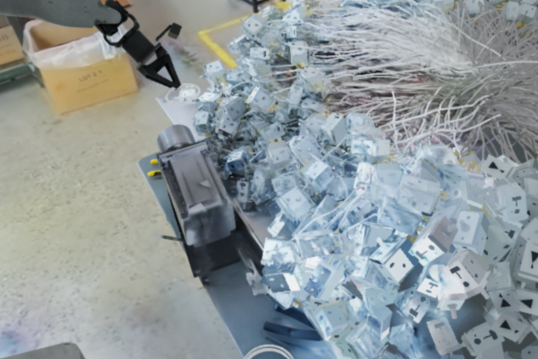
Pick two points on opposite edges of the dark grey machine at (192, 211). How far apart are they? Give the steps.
Real size ≈ 28.2 cm
Edges: (180, 124), (201, 275)
Size in the image = sqrt((201 - 180)^2 + (275 - 124)^2) = 152 px
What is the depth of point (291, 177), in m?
0.882
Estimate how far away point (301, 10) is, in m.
1.127
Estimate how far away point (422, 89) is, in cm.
112.0
